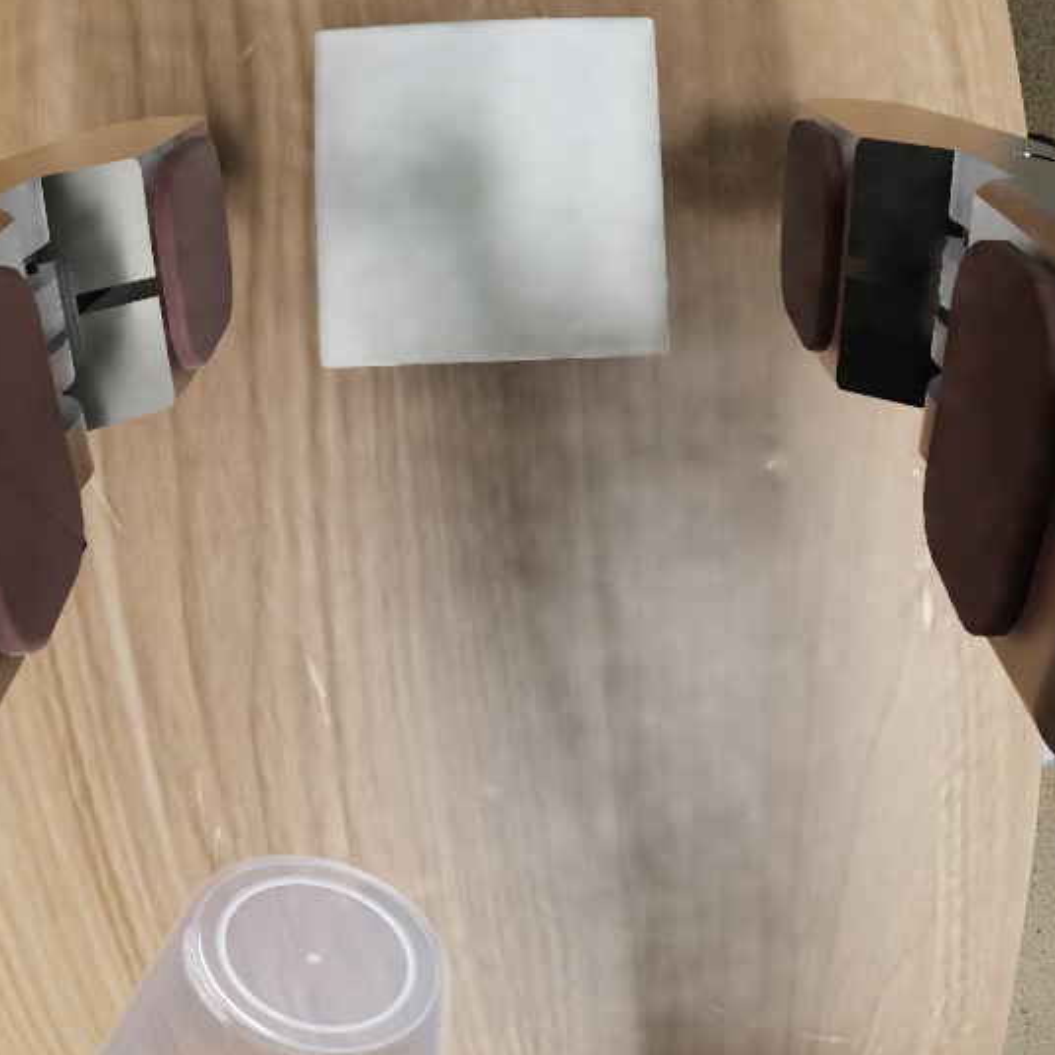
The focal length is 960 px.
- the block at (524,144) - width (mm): 53
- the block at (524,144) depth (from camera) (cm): 14.1
